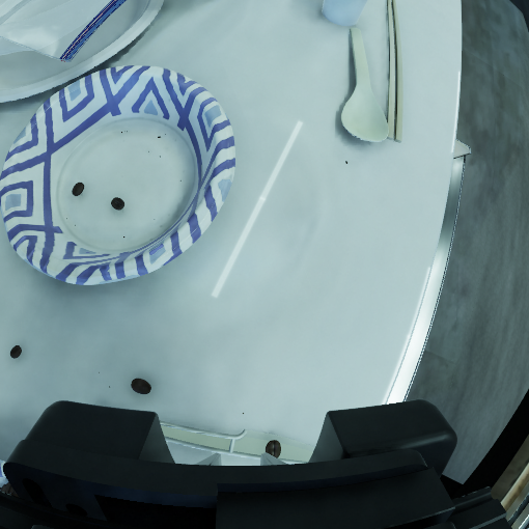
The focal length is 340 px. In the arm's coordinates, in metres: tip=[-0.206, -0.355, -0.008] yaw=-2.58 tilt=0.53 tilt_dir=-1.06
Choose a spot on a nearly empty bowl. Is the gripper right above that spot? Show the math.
Nearly empty bowl: pixel (161, 128)
Where the gripper would land: (238, 438)
Offset right in the picture ≈ -0.054 m
Offset up in the picture ≈ 0.200 m
Picture right, in the arm's axes = (cos(yaw), sin(yaw)) = (cos(-2.58), sin(-2.58)) = (-0.846, -0.533)
Picture up, in the arm's axes = (-sin(yaw), cos(yaw)) = (0.533, -0.846)
Move = offset right * picture right + offset up * picture up = -0.054 * (-0.846, -0.533) + 0.200 * (0.533, -0.846) = (0.152, -0.140) m
New position = tip + move = (-0.206, -0.355) + (0.152, -0.140) = (-0.054, -0.495) m
Distance to move = sqrt(0.152^2 + (-0.140)^2) = 0.207 m
Lined up (within 0.02 m)? 0.207 >= 0.02, so no
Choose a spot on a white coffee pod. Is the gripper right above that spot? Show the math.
White coffee pod: pixel (346, 8)
Where the gripper would land: (238, 438)
Offset right in the picture ≈ 0.099 m
Offset up in the picture ≈ 0.334 m
Picture right, in the arm's axes = (cos(yaw), sin(yaw)) = (cos(-2.58), sin(-2.58)) = (-0.846, -0.533)
Picture up, in the arm's axes = (-sin(yaw), cos(yaw)) = (0.533, -0.846)
Move = offset right * picture right + offset up * picture up = 0.099 * (-0.846, -0.533) + 0.334 * (0.533, -0.846) = (0.094, -0.335) m
New position = tip + move = (-0.206, -0.355) + (0.094, -0.335) = (-0.112, -0.690) m
Distance to move = sqrt(0.094^2 + (-0.335)^2) = 0.348 m
Lined up (within 0.02 m)? 0.348 >= 0.02, so no
